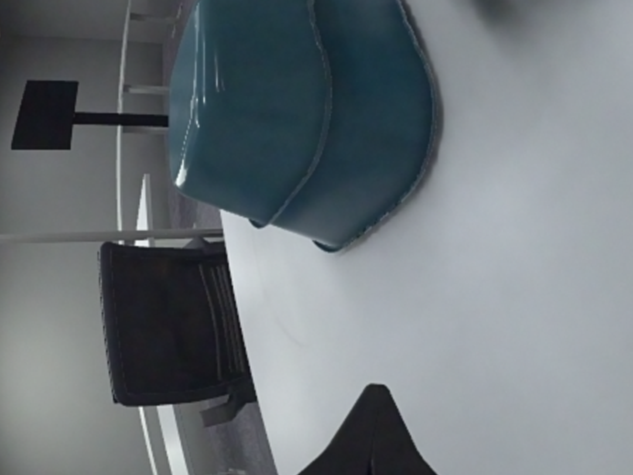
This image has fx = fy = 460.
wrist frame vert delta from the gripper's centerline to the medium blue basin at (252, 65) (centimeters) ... 7 up
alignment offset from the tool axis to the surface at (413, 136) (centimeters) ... 2 to the right and 2 up
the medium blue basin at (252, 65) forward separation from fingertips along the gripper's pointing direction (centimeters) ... 19
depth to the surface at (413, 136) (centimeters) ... 29
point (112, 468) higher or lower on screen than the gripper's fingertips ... lower
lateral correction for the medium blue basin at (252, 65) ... left
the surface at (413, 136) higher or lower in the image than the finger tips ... higher
